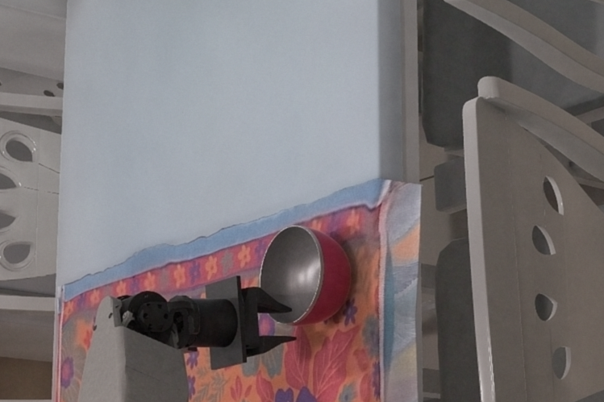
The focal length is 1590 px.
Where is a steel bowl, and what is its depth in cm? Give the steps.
Location: (305, 261)
Edge pixels: (305, 226), (305, 325)
Apparent span = 325 - 226 = 99 px
Actual span ~ 12.0 cm
Depth = focal length * actual span / apparent span = 1590 * 12.0 / 99 = 192.7 cm
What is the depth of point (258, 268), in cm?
210.8
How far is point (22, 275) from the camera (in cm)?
261.9
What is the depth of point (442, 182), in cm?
292.3
